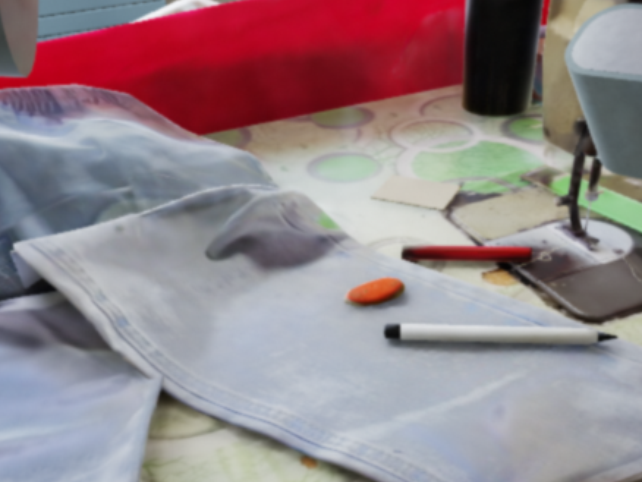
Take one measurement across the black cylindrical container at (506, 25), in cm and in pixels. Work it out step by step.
True span ≈ 7.3 cm
Edge pixels: (463, 51), (537, 54)
Span in pixels = √((537 − 463)² + (54 − 51)²) = 74 px
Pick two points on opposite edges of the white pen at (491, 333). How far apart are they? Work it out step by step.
True span ≈ 13.6 cm
Edge pixels: (384, 330), (618, 337)
Span in pixels = √((618 − 384)² + (337 − 330)²) = 234 px
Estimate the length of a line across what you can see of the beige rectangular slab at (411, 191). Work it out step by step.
True span ≈ 6.4 cm
Edge pixels: (381, 186), (452, 198)
Span in pixels = √((452 − 381)² + (198 − 186)²) = 72 px
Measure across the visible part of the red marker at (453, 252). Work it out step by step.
True span ≈ 9.1 cm
Edge pixels: (401, 252), (531, 254)
Span in pixels = √((531 − 401)² + (254 − 252)²) = 130 px
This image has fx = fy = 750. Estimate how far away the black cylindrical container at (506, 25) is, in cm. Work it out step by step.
Depth = focal length × true span / span in pixels = 750 × 7.3 / 74 = 74.0 cm
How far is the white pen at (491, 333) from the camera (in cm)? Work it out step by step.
Depth = focal length × true span / span in pixels = 750 × 13.6 / 234 = 43.6 cm
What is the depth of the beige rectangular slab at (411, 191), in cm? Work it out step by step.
Depth = focal length × true span / span in pixels = 750 × 6.4 / 72 = 66.7 cm
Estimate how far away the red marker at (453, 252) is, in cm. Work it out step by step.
Depth = focal length × true span / span in pixels = 750 × 9.1 / 130 = 52.5 cm
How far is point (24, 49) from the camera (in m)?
0.135
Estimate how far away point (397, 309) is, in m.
0.491
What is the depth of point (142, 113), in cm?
72.1
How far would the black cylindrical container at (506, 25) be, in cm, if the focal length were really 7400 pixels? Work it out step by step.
Depth = focal length × true span / span in pixels = 7400 × 7.3 / 74 = 730.0 cm
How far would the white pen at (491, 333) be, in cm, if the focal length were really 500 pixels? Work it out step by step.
Depth = focal length × true span / span in pixels = 500 × 13.6 / 234 = 29.1 cm
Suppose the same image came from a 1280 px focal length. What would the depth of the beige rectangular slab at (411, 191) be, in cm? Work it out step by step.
Depth = focal length × true span / span in pixels = 1280 × 6.4 / 72 = 113.8 cm
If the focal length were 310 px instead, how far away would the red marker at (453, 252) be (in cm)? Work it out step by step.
Depth = focal length × true span / span in pixels = 310 × 9.1 / 130 = 21.7 cm
